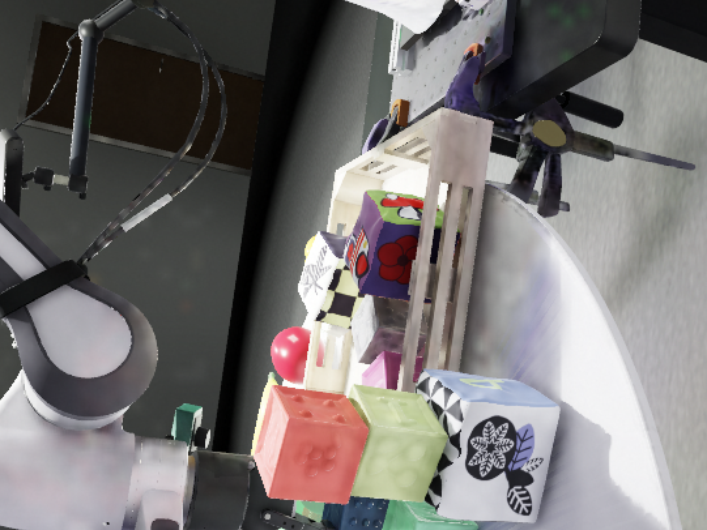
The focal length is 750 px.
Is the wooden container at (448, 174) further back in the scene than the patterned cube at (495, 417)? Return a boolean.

true

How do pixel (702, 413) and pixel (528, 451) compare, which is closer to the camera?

pixel (528, 451)

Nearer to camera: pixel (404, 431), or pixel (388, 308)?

pixel (404, 431)

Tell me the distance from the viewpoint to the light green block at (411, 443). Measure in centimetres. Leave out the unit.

46.8

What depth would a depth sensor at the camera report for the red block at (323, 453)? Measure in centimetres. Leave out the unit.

45.2

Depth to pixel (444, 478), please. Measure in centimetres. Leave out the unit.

46.9

